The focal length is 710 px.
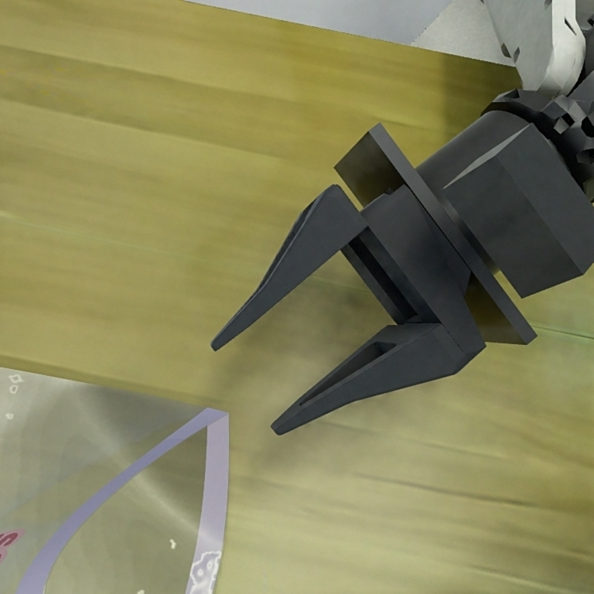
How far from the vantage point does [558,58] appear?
0.978ft

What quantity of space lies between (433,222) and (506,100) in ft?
0.237

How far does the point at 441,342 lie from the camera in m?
0.267

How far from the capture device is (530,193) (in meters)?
0.199

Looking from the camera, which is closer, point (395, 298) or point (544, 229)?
point (544, 229)

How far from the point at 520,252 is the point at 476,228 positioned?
0.050ft

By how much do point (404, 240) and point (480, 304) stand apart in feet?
0.147

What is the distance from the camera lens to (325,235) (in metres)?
0.263

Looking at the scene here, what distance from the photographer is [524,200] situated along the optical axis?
7.81 inches

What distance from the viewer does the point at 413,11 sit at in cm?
143.9

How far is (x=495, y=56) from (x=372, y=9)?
423mm

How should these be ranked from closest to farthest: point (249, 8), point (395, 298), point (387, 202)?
point (387, 202)
point (395, 298)
point (249, 8)

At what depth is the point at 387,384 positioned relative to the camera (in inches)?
10.75

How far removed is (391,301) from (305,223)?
0.068 m

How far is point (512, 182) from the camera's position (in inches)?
7.78

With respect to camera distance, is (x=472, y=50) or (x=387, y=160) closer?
(x=387, y=160)

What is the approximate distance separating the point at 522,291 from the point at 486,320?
0.250 feet

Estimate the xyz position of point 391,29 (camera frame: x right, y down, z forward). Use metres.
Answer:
(0.190, -0.536, 1.420)

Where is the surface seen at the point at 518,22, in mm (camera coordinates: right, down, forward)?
(106, -131, 338)

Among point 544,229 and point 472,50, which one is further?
point 472,50

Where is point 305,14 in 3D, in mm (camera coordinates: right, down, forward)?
(18, -568, 1422)

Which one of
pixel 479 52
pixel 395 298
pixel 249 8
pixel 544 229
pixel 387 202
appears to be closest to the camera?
pixel 544 229

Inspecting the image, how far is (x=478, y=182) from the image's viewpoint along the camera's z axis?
20.5 centimetres
